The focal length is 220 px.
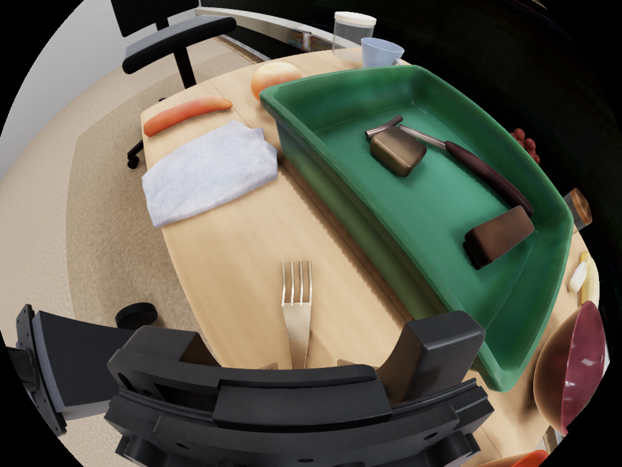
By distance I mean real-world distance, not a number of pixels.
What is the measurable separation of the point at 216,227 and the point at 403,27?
0.790 metres

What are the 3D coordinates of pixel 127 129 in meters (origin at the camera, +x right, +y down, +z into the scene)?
(-1.117, -0.632, 0.941)

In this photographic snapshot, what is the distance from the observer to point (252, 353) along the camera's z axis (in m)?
0.150

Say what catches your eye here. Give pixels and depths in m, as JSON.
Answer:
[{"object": "dark brown block", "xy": [478, 244], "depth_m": 0.168}, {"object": "metal utensil", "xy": [295, 321], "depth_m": 0.156}, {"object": "grey cloth", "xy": [185, 186], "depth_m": 0.204}, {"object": "clear container", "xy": [352, 49], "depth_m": 0.339}]

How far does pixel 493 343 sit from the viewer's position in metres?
0.130

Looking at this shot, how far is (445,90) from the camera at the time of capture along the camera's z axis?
246mm

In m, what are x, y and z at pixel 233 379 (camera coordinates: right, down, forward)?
(-0.014, 0.026, 0.032)

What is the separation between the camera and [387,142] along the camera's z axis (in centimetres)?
21.6

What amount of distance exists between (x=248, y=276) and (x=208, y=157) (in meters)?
0.138

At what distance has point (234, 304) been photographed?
165 millimetres

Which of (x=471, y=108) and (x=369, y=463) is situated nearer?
(x=369, y=463)

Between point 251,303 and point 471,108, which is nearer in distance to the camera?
point 251,303

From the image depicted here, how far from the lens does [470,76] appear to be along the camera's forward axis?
15.49 inches

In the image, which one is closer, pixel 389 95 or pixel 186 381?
pixel 186 381

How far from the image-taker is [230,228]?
19.3 cm

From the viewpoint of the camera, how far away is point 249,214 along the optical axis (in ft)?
0.657

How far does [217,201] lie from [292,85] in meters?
0.143

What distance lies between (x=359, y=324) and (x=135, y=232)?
86.7 centimetres
